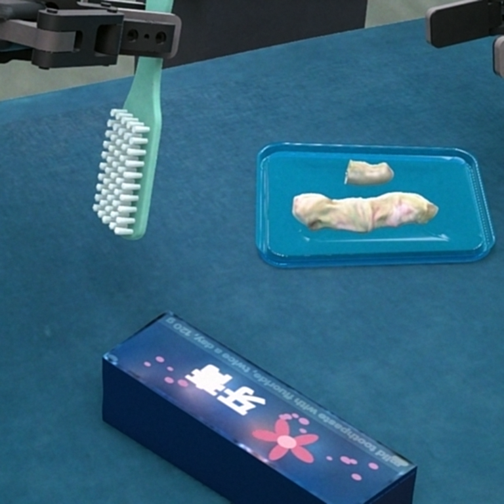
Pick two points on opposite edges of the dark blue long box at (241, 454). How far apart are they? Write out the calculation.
Actual span: about 6.4 cm
Opposite edges: (217, 493), (286, 383)
Apparent span = sqrt((286 - 217)^2 + (493 - 383)^2) = 130 px
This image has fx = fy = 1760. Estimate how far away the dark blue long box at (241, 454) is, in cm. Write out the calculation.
Distance from the camera = focal length * actual span / apparent span = 1760 * 6.4 / 130 = 86.6 cm
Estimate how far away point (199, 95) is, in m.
1.16
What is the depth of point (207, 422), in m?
0.85
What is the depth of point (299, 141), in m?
1.12
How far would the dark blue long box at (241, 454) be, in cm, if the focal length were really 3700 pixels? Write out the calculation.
Distance from the camera = focal length * actual span / apparent span = 3700 * 6.4 / 130 = 182.2 cm
